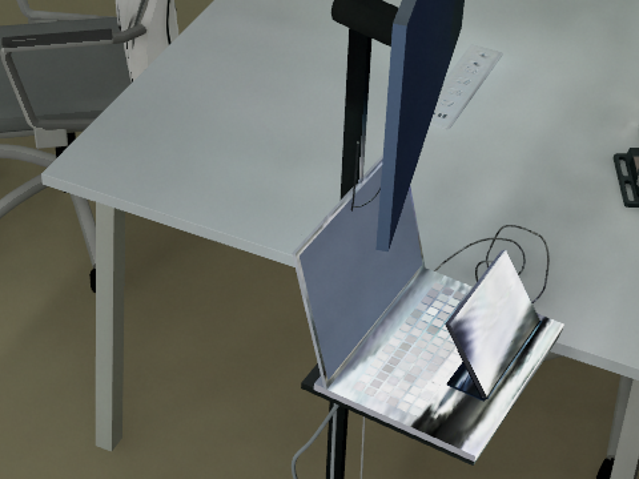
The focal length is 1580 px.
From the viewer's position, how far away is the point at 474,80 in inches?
123.08

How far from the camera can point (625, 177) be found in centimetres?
288.6

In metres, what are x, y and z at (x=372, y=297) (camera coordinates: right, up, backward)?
(0.080, -0.088, -2.394)

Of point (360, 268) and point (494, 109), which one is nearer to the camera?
point (360, 268)

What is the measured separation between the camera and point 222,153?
2.940m

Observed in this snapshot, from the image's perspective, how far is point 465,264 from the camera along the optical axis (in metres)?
2.712

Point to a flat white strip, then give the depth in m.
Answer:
[449, 109], 3.050 m

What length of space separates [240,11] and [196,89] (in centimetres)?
29.5

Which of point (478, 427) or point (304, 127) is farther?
point (304, 127)

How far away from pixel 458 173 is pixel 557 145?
211 millimetres

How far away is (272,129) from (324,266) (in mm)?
785

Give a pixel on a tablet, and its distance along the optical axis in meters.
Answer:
(487, 347), 2.325 meters

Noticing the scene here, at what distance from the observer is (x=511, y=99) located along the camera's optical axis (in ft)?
10.118

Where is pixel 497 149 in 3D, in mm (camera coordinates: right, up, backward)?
(333, 168, -2960)

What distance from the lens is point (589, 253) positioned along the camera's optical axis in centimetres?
273.7

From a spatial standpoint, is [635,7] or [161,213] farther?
[635,7]

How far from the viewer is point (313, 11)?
331.5 cm

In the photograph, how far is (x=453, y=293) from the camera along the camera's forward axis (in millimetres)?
2491

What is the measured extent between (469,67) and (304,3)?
1.332 ft
